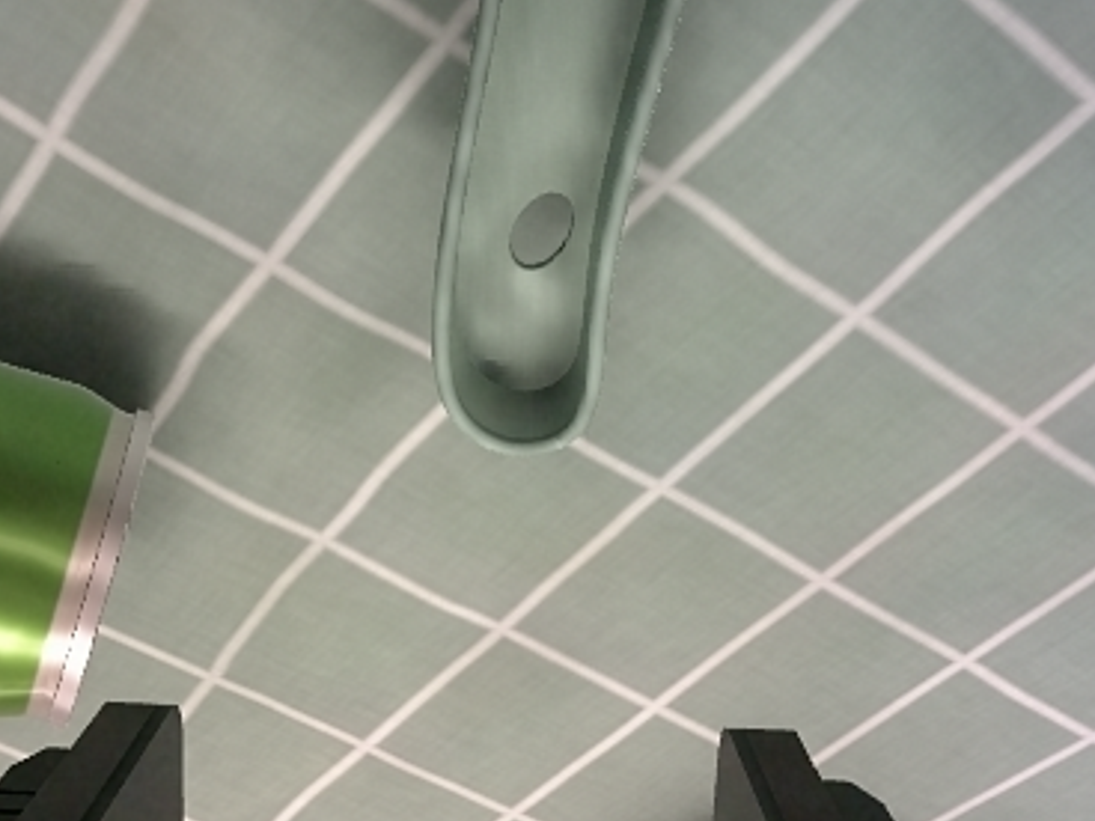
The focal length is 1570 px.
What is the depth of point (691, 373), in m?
0.256
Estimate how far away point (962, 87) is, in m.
0.219
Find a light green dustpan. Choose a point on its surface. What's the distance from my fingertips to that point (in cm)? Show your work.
Where the fingertips would meet: pixel (445, 820), depth ≈ 15.4 cm
Light green dustpan: pixel (584, 120), depth ≈ 19.2 cm
Ahead = object depth - fingertip depth = 19.2 - 15.4 = 3.8 cm
Right of the fingertips ≈ 1.6 cm
Down from the fingertips ≈ -7.8 cm
Straight-line distance = √(ahead² + right² + down²) = √(3.8² + 1.6² + (-7.8)²) = 8.8 cm
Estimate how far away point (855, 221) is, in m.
0.235
